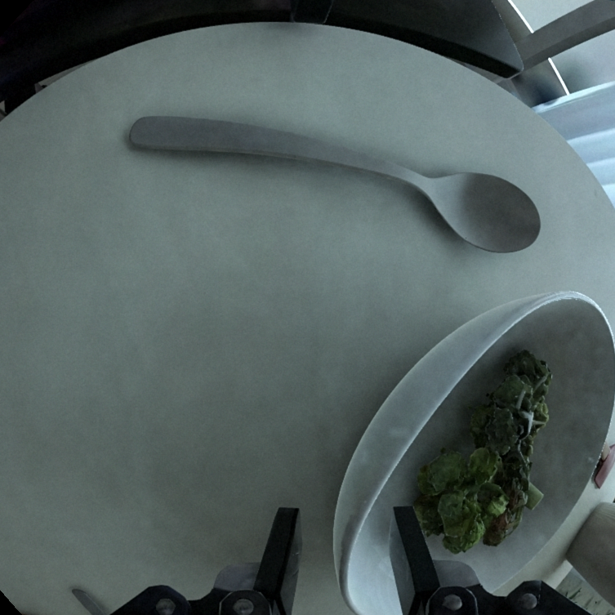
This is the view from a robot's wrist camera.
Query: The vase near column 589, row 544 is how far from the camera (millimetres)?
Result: 211
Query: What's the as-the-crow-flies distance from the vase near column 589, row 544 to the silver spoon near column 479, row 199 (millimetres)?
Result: 558
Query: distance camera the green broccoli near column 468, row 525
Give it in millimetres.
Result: 95
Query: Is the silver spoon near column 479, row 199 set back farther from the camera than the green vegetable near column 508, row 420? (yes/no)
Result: yes
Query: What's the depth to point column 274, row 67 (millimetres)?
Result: 102
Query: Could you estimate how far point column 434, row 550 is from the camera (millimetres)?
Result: 124
